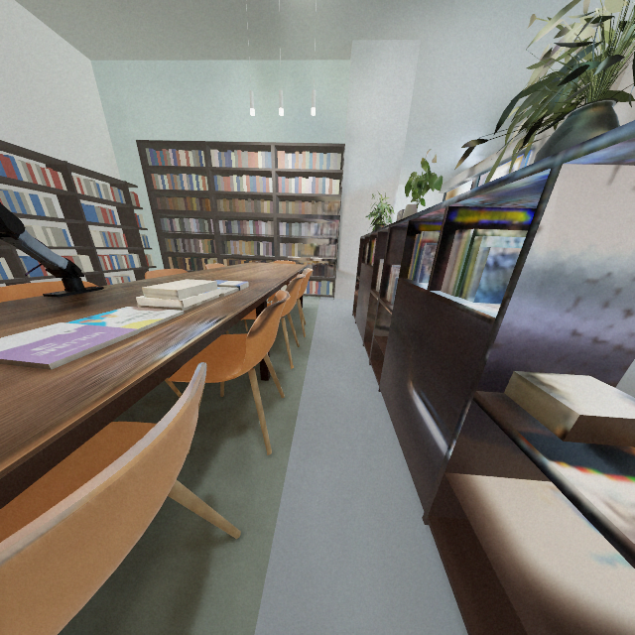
Tell me: the chair at (247, 354) or the point at (59, 582), which is nearer the camera? Tell me briefly.

The point at (59, 582) is in front.

Estimate, in the real 3D scene, the distance from the point at (202, 568) to the chair at (247, 354). Tell me briefly.

0.689 m or so.

Estimate depth: the point at (202, 568). Tell me briefly.

Depth: 0.628 m.

